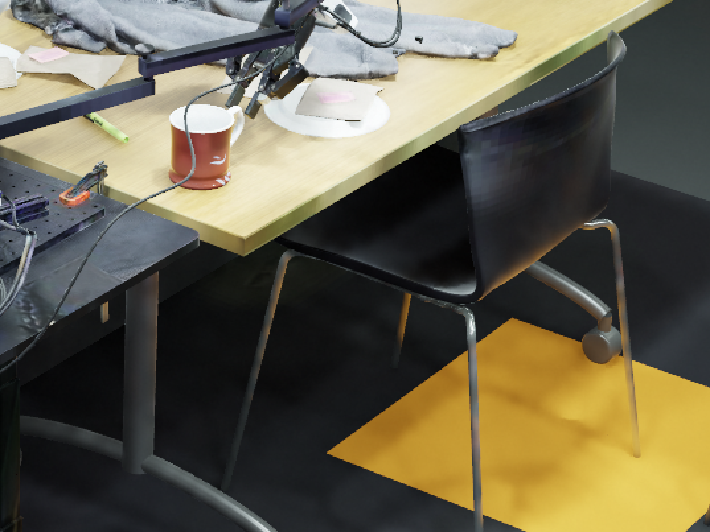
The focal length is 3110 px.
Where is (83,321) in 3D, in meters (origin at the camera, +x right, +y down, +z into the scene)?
(-0.485, 0.099, 5.560)

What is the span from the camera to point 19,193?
14.299ft

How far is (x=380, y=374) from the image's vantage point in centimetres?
555.6

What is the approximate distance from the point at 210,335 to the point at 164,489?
0.533m

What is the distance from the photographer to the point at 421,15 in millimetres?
4950

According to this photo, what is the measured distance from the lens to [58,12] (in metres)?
4.844

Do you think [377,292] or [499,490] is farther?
[377,292]

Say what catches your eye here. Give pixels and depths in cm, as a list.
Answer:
- chair (508, 205): 477.9 cm
- white plate (378, 108): 469.4 cm
- brown napkin (90, 65): 478.1 cm

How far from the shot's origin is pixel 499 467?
5289 millimetres

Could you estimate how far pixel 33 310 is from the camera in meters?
4.092

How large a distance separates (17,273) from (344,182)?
63.9 cm

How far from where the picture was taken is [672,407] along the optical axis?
5.498 m

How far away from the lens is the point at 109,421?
5366 millimetres

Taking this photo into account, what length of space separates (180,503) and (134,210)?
0.918 meters

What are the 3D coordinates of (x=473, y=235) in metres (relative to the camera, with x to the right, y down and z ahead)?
(0.182, -0.047, 4.754)

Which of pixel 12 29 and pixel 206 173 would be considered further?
pixel 12 29

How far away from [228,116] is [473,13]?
2.392 feet

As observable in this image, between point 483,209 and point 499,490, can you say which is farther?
point 499,490
